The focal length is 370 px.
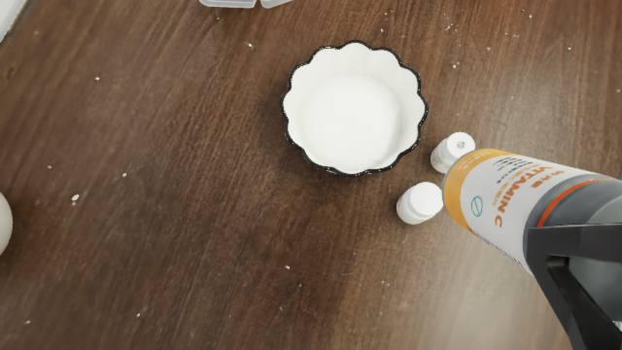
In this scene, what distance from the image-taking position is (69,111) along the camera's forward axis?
1.370 feet

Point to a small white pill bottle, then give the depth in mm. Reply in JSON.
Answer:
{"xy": [404, 208], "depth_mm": 339}

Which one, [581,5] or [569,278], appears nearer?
[569,278]

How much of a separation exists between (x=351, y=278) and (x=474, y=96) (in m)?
0.234

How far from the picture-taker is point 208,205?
385mm

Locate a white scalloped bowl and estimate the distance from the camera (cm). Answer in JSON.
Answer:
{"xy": [365, 124], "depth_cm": 39.1}

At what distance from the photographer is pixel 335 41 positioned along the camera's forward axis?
0.424 meters

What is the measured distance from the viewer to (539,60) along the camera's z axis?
407 mm

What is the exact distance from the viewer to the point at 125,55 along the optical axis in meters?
0.431

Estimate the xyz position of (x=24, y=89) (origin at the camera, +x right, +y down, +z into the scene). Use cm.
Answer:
(-32.9, -9.8, 42.7)

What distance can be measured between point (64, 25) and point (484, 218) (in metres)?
0.503

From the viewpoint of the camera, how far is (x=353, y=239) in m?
0.371

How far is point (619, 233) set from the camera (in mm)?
92

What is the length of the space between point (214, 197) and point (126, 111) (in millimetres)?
144

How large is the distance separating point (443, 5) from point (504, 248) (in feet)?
1.144

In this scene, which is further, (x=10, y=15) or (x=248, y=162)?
(x=10, y=15)

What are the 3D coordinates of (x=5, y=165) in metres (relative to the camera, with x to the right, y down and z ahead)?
(-0.333, -0.010, 0.406)

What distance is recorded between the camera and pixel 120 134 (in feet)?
1.339

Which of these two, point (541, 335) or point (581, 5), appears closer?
point (541, 335)
